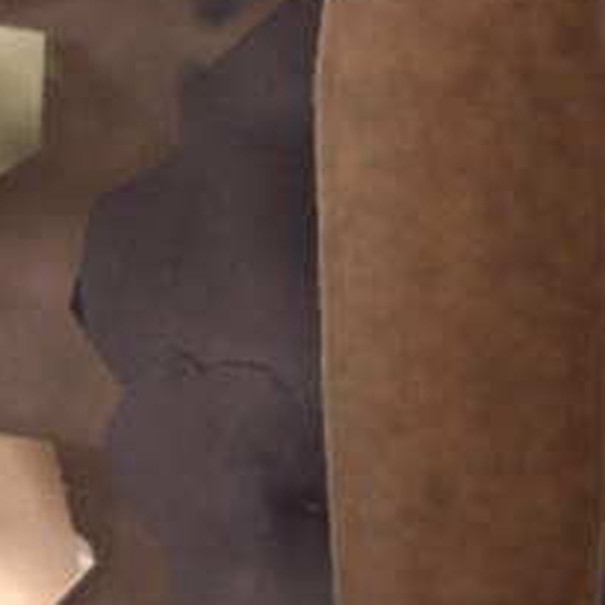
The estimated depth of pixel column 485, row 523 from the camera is 5 inches.
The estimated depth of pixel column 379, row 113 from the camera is 5 inches.
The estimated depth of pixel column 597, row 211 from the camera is 5 inches.
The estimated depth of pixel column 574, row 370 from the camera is 5 inches.
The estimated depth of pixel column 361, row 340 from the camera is 5 inches.
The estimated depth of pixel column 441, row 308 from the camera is 5 inches.
